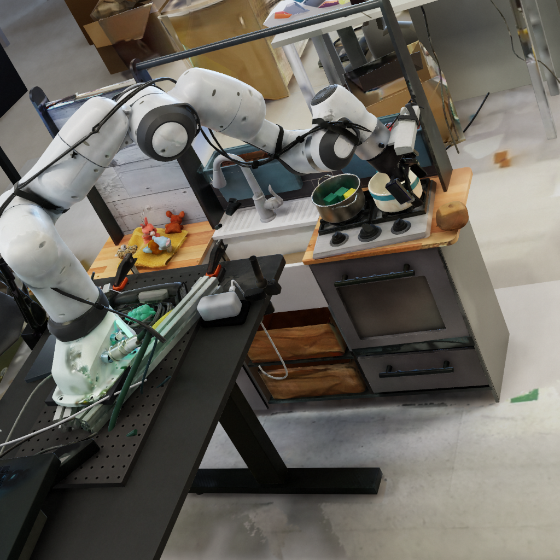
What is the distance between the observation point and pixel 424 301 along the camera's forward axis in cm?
237.4

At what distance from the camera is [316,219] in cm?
248.0

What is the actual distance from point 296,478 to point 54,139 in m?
1.213

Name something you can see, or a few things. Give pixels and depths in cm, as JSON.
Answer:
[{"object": "silver pot", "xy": [328, 187], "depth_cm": 241.9}, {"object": "handheld enabling switch", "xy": [145, 297], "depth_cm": 211.8}, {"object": "white rounded box", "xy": [213, 308], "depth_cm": 200.4}, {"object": "oven door", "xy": [371, 310], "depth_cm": 243.7}, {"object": "brown toy bread", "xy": [454, 220], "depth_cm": 217.1}]

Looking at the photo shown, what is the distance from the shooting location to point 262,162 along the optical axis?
6.700ft

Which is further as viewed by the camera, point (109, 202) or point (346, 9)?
point (109, 202)

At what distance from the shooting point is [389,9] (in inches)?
83.12

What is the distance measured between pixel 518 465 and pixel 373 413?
475 millimetres

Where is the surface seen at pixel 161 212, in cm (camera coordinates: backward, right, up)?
(-273.2, -34.3, 19.5)

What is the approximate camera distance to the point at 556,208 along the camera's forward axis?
3.067 m

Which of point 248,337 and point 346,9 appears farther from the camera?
point 346,9

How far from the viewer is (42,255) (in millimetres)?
1722

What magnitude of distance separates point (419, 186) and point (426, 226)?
0.109 meters

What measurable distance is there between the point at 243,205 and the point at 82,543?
1220 mm

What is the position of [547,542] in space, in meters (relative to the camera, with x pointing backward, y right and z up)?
(-2.154, 0.608, -0.598)

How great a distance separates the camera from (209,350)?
197.3 cm

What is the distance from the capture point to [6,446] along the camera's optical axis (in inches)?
78.59

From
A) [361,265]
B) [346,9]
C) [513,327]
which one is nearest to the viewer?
[346,9]
